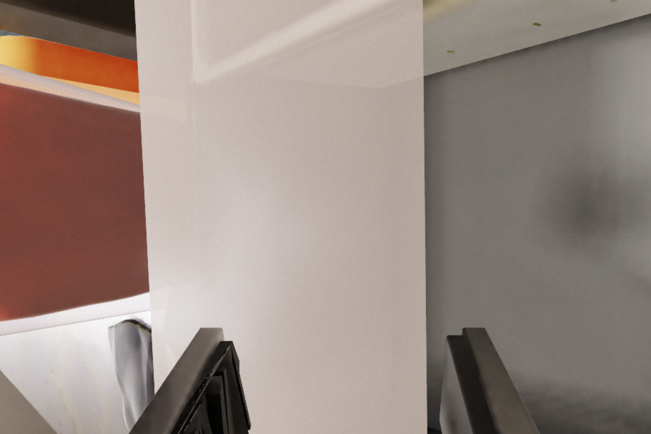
sideways alignment to the surface at <584, 391> ... Right 7.0 cm.
TCP lateral offset to the surface at <83, 56> ... Left 14.9 cm.
the surface at <83, 56> forward offset from the jaw tips along the gripper's axis ... 22.1 cm.
